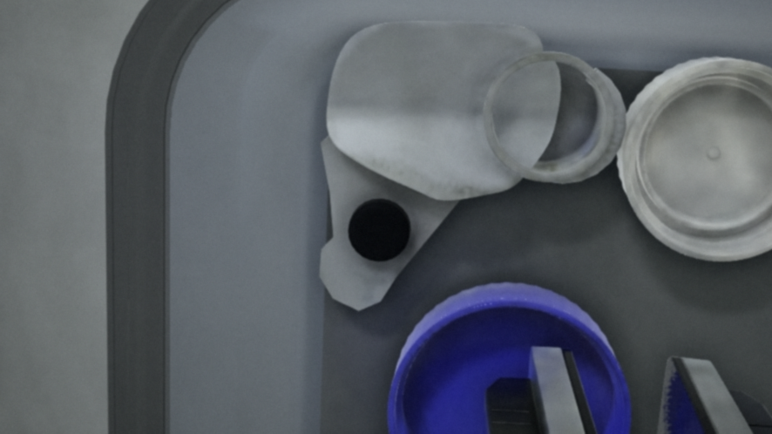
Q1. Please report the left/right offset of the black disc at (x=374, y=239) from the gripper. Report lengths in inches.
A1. 1.5 in to the left

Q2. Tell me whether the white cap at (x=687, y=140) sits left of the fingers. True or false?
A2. False

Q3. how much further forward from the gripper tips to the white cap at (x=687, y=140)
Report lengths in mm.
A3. 13 mm

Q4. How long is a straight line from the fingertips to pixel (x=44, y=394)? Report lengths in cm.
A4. 10.1 cm

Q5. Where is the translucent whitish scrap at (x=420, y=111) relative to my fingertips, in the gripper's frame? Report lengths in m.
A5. 0.031 m to the left; 0.047 m up; 0.010 m forward

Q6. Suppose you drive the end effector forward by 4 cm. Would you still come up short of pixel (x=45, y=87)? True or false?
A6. False

